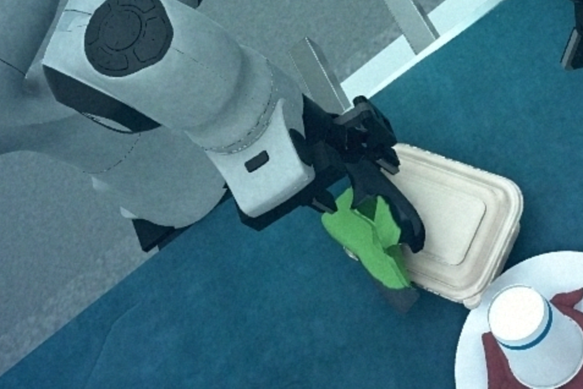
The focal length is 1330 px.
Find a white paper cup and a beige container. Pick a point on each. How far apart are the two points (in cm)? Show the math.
White paper cup: at (543, 363), depth: about 111.7 cm
Beige container: at (515, 230), depth: about 125.1 cm
Gap in the image plane: about 9.9 cm
Depth gap = 125.1 - 111.7 = 13.4 cm
Total distance = sqrt(gap in the image plane^2 + depth gap^2) = sqrt(9.9^2 + 13.4^2) = 16.7 cm
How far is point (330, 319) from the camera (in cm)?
134.4
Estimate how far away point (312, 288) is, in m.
1.37
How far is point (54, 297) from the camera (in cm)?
260.7
